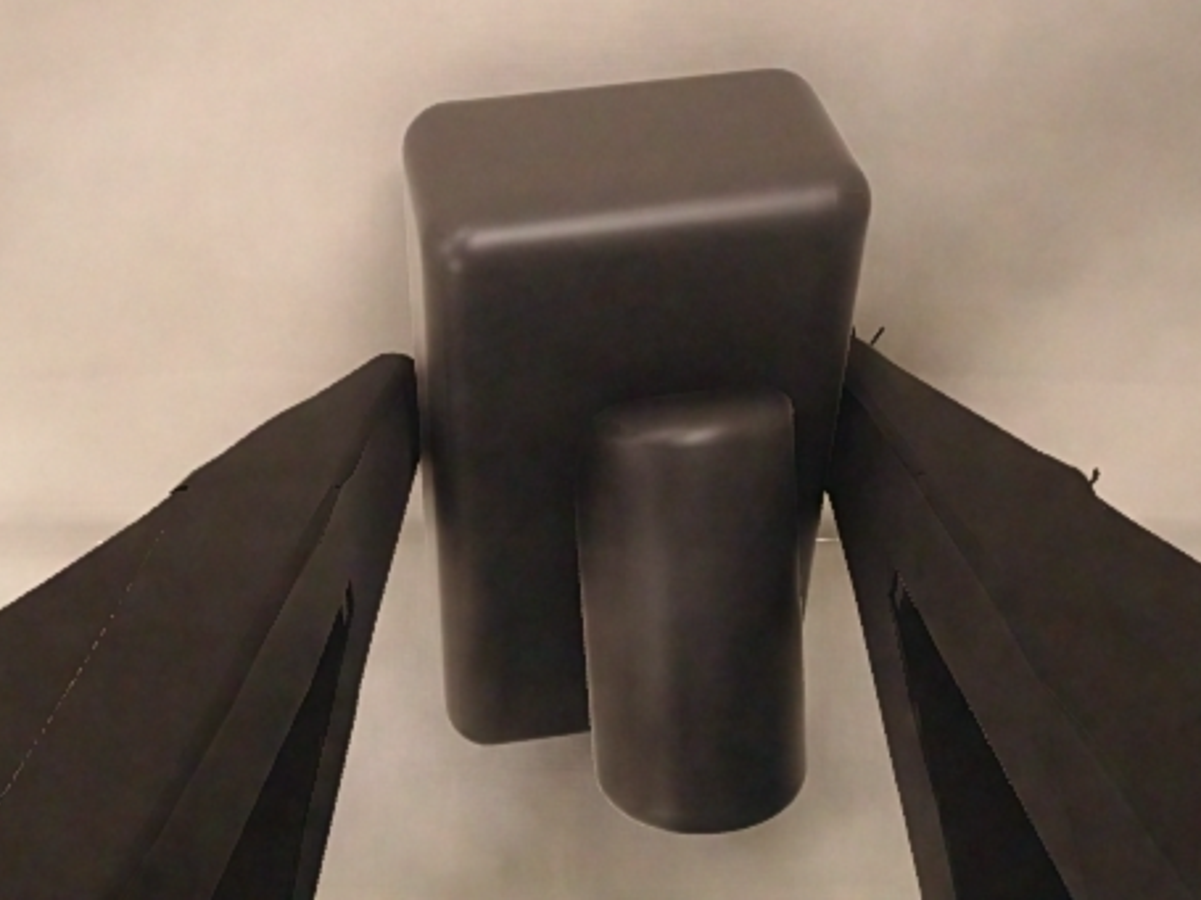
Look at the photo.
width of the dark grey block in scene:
3.4 centimeters
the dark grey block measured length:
5.9 centimeters
